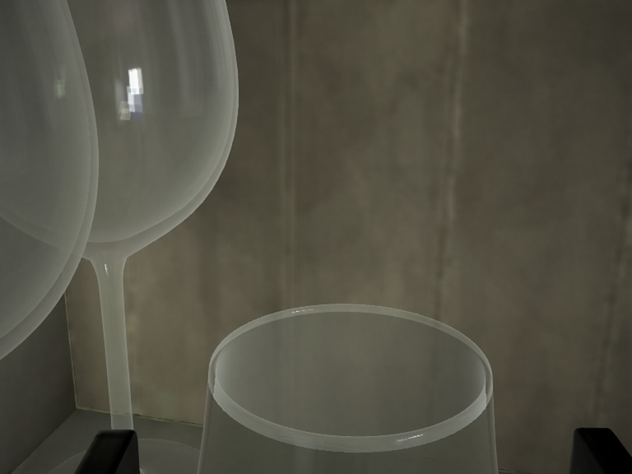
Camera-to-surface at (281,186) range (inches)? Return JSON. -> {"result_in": 12.0}
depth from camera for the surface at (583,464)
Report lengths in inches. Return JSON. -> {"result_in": 5.5}
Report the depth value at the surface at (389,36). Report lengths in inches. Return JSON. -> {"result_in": 10.8}
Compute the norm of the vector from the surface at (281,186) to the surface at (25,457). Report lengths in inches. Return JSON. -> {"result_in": 6.4}
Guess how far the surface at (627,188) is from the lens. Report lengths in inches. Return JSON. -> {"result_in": 10.7}
